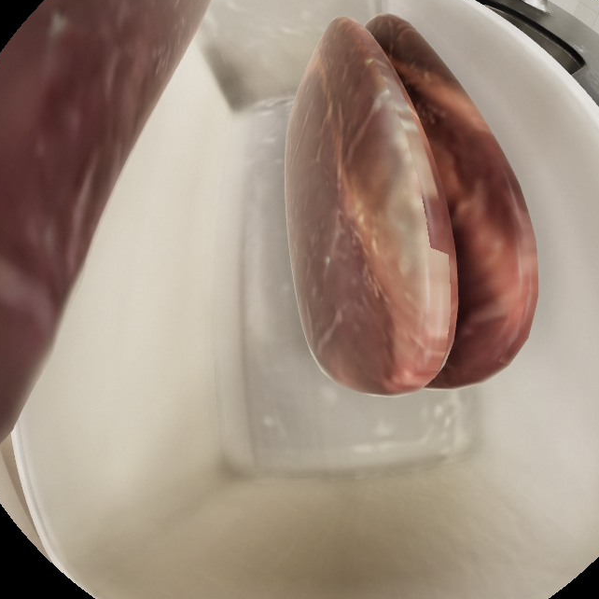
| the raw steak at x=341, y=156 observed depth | 89 millimetres |
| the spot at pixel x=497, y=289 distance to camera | 61 millimetres |
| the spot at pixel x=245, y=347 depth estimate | 154 millimetres |
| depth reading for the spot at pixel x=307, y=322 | 122 millimetres |
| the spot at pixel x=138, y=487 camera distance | 78 millimetres |
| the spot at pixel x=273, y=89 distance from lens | 197 millimetres |
